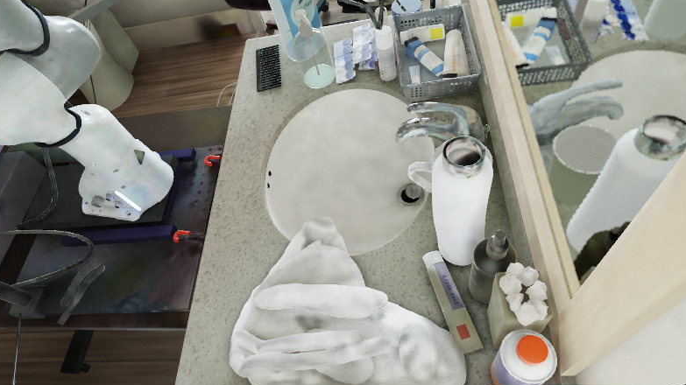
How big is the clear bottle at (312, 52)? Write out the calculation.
Physical size ≈ 17.4 cm
Opposite edges: (298, 9), (324, 86)
Apparent size = sqrt((324 - 298)^2 + (86 - 9)^2) = 81 px
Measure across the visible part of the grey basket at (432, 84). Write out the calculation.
Physical size ≈ 15.7 cm
Opposite edges: (396, 59), (474, 46)
Apparent size = sqrt((474 - 396)^2 + (59 - 46)^2) = 79 px
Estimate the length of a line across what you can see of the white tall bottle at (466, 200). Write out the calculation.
Physical size ≈ 7.0 cm
Opposite edges: (431, 200), (487, 200)
Apparent size = 487 - 431 = 56 px
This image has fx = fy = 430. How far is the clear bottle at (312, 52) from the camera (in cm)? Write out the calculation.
Distance from the camera = focal length * physical size / apparent size = 430 * 17.4 / 81 = 92.4 cm
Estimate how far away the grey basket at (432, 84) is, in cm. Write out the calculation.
Distance from the camera = focal length * physical size / apparent size = 430 * 15.7 / 79 = 85.5 cm
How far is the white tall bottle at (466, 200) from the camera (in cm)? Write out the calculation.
Distance from the camera = focal length * physical size / apparent size = 430 * 7.0 / 56 = 53.8 cm
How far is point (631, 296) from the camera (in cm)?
32.0
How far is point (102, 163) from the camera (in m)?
0.84
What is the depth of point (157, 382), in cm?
163.2
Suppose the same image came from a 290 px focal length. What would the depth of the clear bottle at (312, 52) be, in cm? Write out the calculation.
Distance from the camera = focal length * physical size / apparent size = 290 * 17.4 / 81 = 62.3 cm
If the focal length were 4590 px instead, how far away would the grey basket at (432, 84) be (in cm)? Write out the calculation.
Distance from the camera = focal length * physical size / apparent size = 4590 * 15.7 / 79 = 912.2 cm
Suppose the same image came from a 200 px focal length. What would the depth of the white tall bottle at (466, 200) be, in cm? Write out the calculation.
Distance from the camera = focal length * physical size / apparent size = 200 * 7.0 / 56 = 25.0 cm
